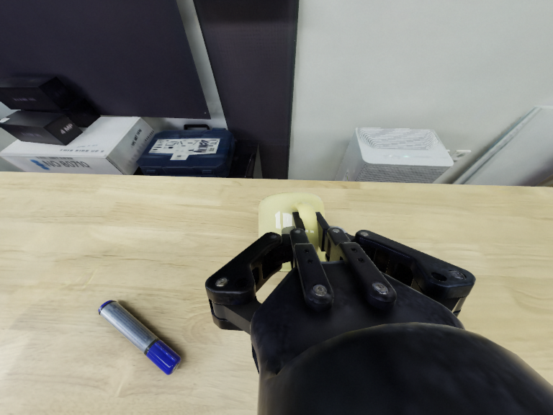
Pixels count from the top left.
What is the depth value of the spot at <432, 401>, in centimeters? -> Roughly 2.7 cm.
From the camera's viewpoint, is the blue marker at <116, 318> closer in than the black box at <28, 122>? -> Yep.
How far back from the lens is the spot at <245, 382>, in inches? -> Roughly 7.6 in.
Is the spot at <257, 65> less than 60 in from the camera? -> Yep.
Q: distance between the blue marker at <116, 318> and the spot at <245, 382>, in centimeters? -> Roughly 17.5 cm.
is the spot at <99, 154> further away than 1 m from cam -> Nope.
